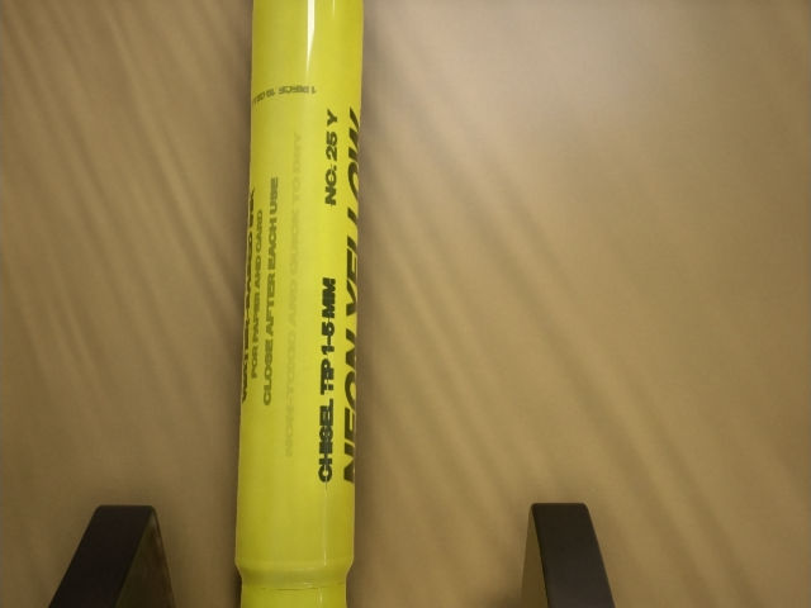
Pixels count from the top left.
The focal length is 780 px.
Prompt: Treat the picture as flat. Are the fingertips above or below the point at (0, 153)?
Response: In the picture, the fingertips are below the point at (0, 153).

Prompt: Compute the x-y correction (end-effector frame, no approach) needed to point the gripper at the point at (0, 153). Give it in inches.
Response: Translate 2.4 in to the left and 1.6 in up.

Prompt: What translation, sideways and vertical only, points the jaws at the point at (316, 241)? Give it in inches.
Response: Correction is 0.2 in to the left and 1.4 in up.

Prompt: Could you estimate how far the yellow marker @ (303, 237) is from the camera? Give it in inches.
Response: The camera is 4.4 in from the yellow marker @ (303, 237).

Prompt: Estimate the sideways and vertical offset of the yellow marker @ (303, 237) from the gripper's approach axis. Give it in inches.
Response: To line the gripper up with the yellow marker @ (303, 237) in its own frame, it should move 0.3 in to the left and 1.4 in up.

